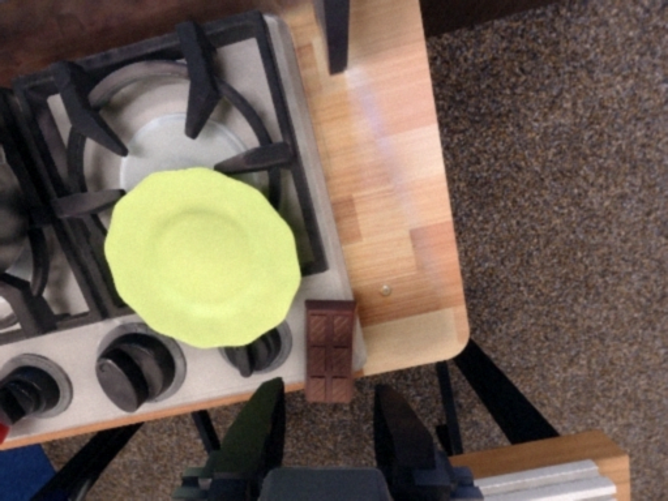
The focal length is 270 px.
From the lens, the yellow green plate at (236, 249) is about 140 mm away.
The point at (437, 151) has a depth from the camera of 161 mm.
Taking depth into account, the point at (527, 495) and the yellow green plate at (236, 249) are 266 mm apart.
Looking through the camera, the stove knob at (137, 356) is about 166 mm away.
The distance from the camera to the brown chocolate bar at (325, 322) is 158 mm.
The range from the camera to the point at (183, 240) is 140 mm.
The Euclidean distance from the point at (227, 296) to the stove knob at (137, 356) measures 78 mm.
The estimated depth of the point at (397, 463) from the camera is 83 mm.
